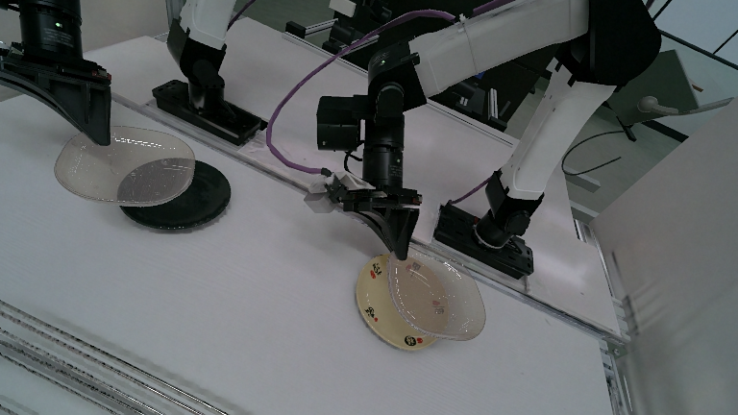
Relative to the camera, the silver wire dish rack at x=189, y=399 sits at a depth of 270 millimetres.
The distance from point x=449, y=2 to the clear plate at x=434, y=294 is 1380 millimetres.
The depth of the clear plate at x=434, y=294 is 470 millimetres.
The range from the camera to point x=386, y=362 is 454 millimetres.
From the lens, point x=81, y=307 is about 386 millimetres away.
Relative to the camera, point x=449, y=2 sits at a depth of 1396 millimetres.
